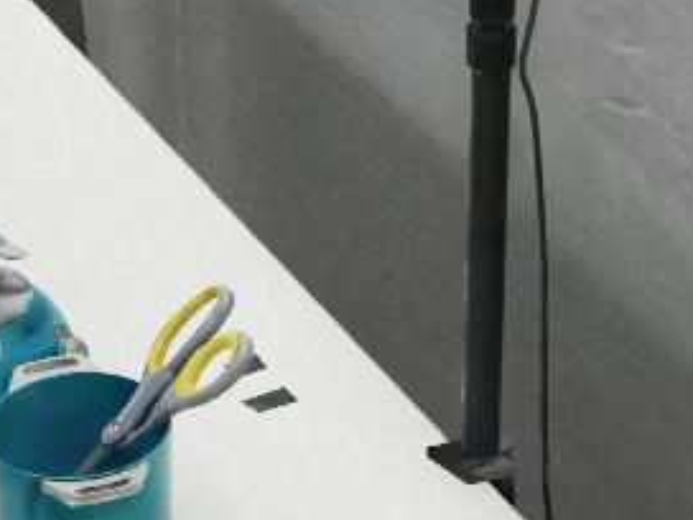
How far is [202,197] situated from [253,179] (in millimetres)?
787

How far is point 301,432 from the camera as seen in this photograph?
11.877ft

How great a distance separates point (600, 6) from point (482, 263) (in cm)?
61.9

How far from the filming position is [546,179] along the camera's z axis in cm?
423.3

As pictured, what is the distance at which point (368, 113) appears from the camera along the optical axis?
443.4 cm

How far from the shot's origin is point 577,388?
430.2 centimetres

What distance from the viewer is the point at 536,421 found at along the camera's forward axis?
4375mm

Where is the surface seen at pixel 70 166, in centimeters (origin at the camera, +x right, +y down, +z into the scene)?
(-18.2, -6.1, 389.4)

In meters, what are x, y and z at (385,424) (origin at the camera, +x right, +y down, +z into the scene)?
(0.024, 0.101, 3.622)

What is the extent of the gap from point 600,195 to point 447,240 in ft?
0.811

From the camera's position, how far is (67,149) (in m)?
3.913

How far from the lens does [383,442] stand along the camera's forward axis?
3.606 meters

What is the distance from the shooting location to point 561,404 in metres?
4.331

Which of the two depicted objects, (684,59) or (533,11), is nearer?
(533,11)

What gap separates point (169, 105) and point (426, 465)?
121.6 centimetres
